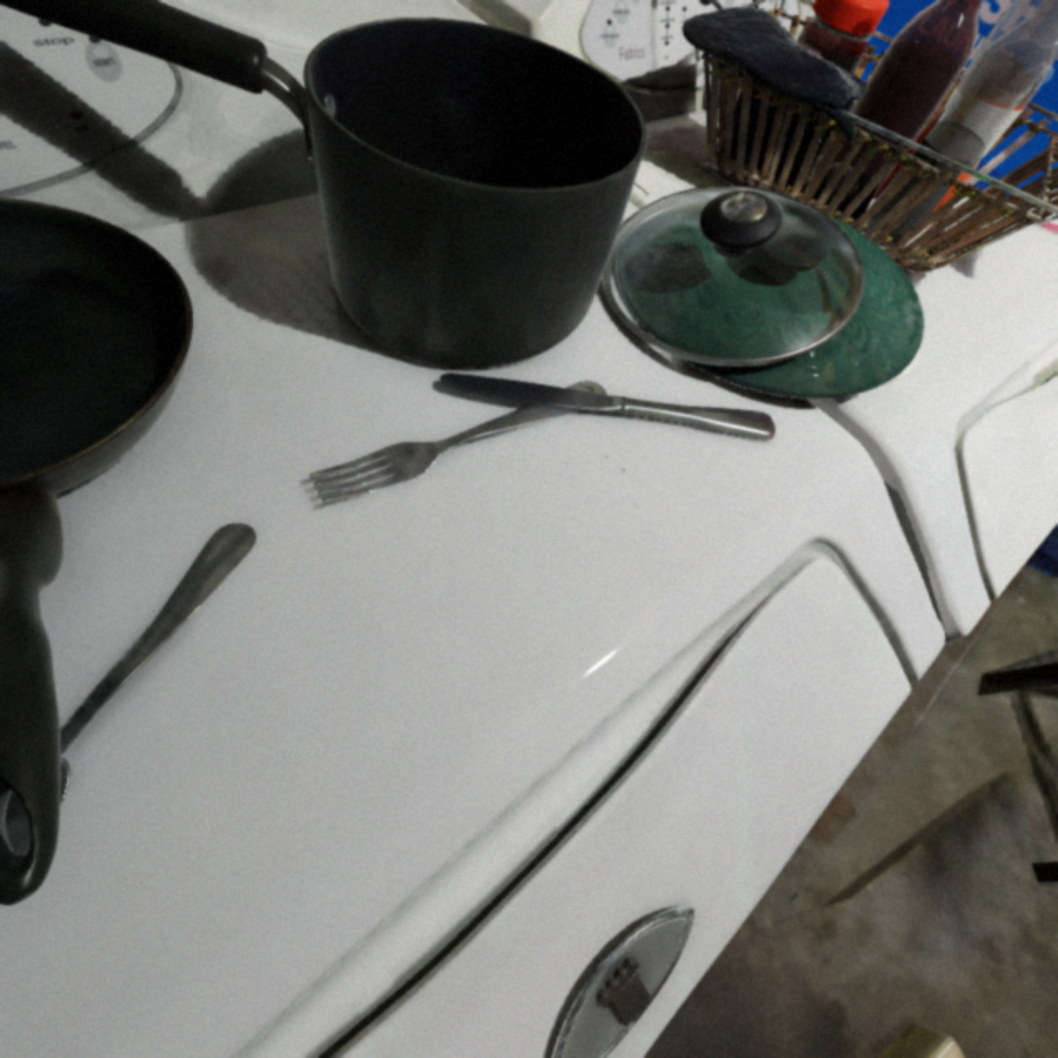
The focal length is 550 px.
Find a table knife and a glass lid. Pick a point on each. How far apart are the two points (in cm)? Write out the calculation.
Table knife: pixel (747, 427), depth ≈ 36.6 cm
Glass lid: pixel (726, 284), depth ≈ 38.3 cm
Difference in the image plane ≈ 10.3 cm
Depth difference = 38.3 − 36.6 = 1.7 cm
Straight-line distance = √(difference in the image plane² + depth difference²) = √(10.3² + 1.7²) = 10.4 cm
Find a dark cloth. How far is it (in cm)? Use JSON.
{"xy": [817, 84], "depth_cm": 43.1}
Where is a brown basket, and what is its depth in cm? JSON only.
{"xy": [920, 262], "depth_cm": 50.7}
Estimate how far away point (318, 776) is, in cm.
22.4
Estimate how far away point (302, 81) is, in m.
0.389
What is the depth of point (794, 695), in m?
0.330
